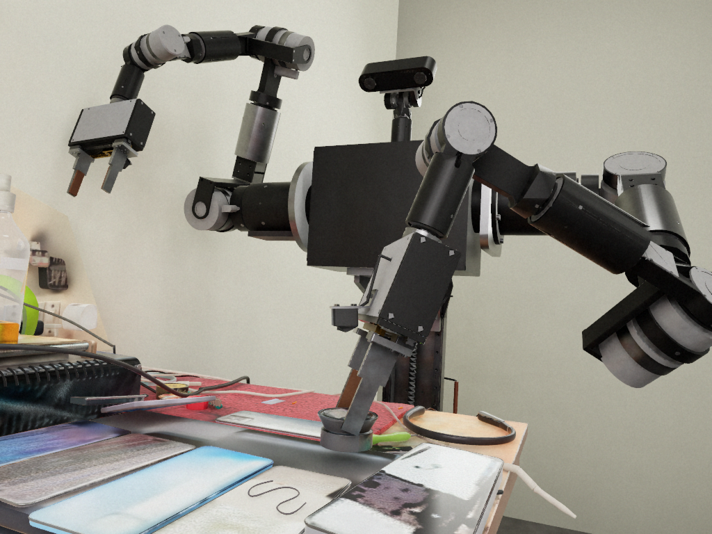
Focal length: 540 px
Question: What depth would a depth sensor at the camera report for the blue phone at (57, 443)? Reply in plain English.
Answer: I'd say 0.478m.

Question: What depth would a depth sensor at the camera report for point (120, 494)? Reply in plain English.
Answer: I'd say 0.361m.

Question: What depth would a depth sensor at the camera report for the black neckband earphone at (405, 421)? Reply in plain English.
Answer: I'd say 0.747m.

